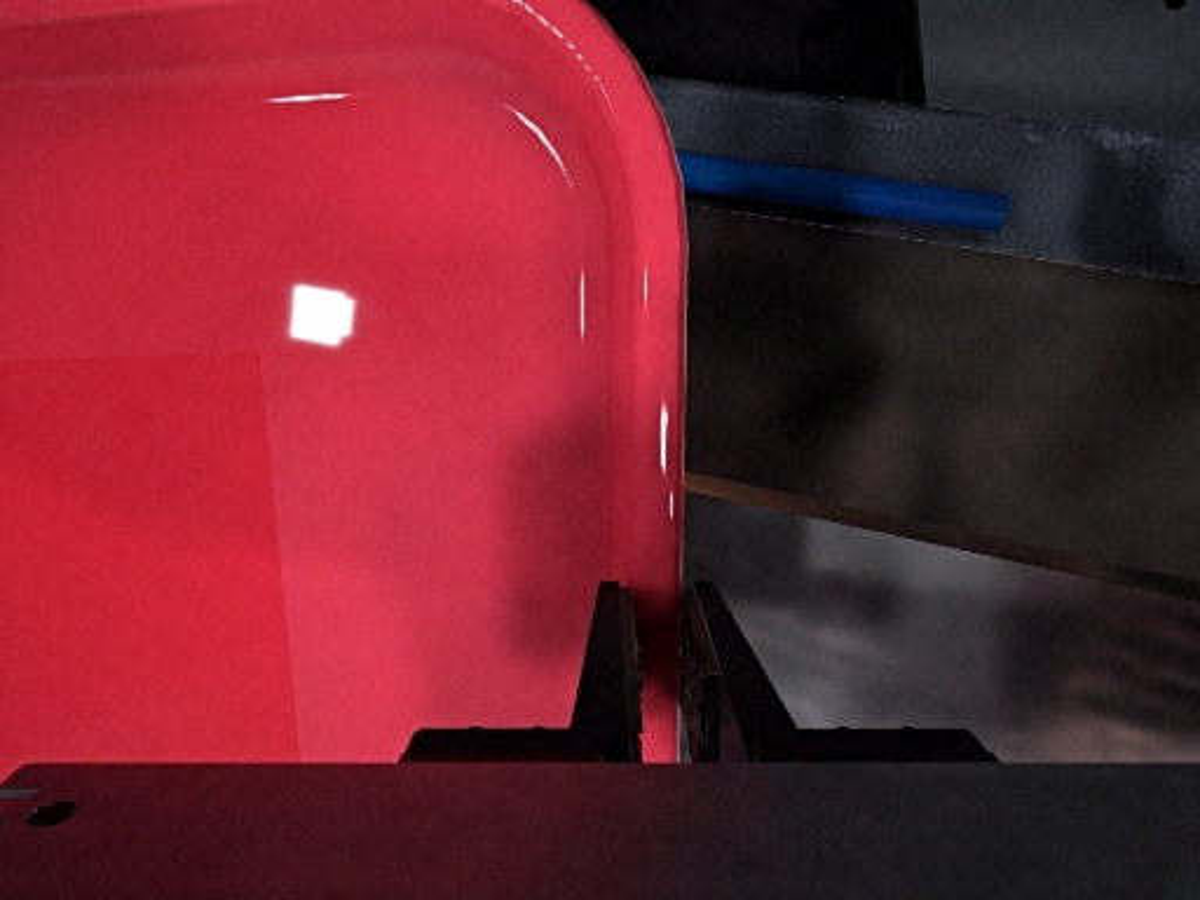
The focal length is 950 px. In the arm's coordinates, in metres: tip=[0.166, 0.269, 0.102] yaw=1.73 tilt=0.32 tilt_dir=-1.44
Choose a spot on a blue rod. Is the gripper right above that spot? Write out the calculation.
Blue rod: at (744, 176)
Going straight down, the gripper lands at: (682, 606)
Error right in the image ≈ -0.021 m (measured in the arm's xy plane; from this camera angle, the point appears right of the landing spot)
Error up in the image ≈ 0.117 m
Image right, in the arm's axes = (cos(yaw), sin(yaw)) = (cos(1.73), sin(1.73)) = (-0.159, 0.987)
Image up, in the arm's axes = (-sin(yaw), cos(yaw)) = (-0.987, -0.159)
Move = error right × image right + error up × image up = -0.021 × (-0.159, 0.987) + 0.117 × (-0.987, -0.159) = (-0.112, -0.039) m
New position = tip + move = (0.166, 0.269) + (-0.112, -0.039) = (0.054, 0.230) m
Distance to move = √((-0.112)² + (-0.039)²) = 0.119 m
Lined up (within 0.02 m)? 0.119 ≥ 0.02, so no
